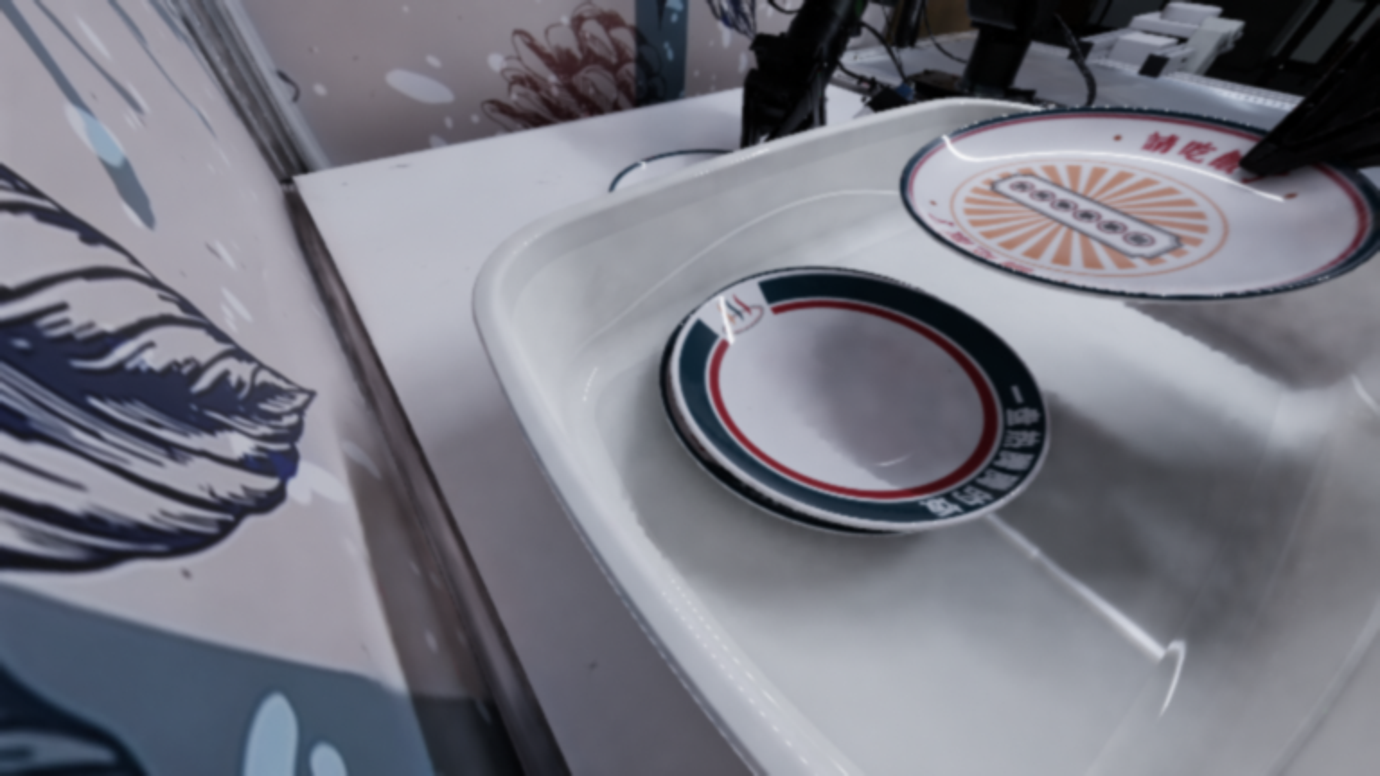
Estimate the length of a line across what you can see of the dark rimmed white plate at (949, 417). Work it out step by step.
Real size ≈ 17.5 cm
Edge pixels: (672, 353), (1049, 447)
Size in pixels = √((1049 − 672)² + (447 − 353)²) = 389 px
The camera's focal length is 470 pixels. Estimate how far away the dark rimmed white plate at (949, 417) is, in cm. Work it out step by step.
Depth = focal length × real size / size in pixels = 470 × 17.5 / 389 = 21.1 cm
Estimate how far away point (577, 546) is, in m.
0.208
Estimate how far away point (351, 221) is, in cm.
39.2
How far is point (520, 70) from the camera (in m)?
0.562
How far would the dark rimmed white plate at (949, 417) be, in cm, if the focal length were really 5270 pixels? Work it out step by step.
Depth = focal length × real size / size in pixels = 5270 × 17.5 / 389 = 237.1 cm
